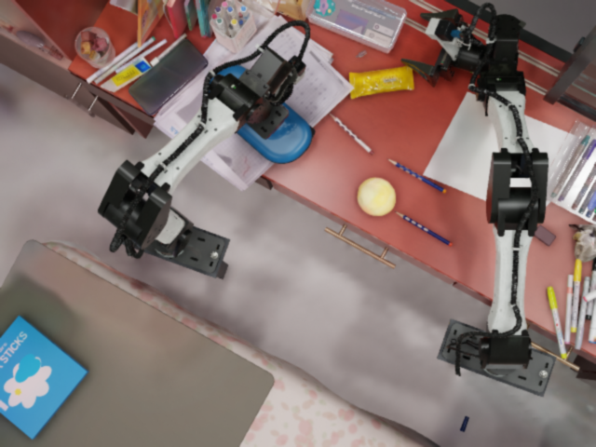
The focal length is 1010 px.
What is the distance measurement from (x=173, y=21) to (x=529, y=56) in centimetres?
69.2

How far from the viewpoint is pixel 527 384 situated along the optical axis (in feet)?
6.22

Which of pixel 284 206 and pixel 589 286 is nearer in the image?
pixel 589 286

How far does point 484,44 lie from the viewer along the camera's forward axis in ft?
6.52

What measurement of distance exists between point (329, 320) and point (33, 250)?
81.7cm

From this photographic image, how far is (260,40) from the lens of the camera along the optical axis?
78.02 inches

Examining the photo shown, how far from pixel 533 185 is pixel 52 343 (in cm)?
115.4

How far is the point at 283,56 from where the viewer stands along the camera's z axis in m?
1.98

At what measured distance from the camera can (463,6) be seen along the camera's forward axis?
2.00m

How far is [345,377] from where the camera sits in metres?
2.68

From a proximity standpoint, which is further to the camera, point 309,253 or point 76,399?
point 309,253

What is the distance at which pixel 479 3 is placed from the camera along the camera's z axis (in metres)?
2.78

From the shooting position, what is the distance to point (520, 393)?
265.5 cm

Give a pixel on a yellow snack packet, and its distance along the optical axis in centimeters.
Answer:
(394, 81), 197.4 centimeters

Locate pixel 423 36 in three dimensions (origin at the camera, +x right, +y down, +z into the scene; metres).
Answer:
(0.247, -0.368, 1.995)

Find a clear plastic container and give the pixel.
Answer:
(101, 47)

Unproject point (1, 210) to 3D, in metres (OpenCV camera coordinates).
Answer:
(-0.812, -0.034, 2.772)

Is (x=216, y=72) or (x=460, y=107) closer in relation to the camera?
(x=216, y=72)

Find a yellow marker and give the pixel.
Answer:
(575, 309)

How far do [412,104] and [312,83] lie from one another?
199 mm

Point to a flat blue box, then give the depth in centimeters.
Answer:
[41,371], 224.5 centimeters
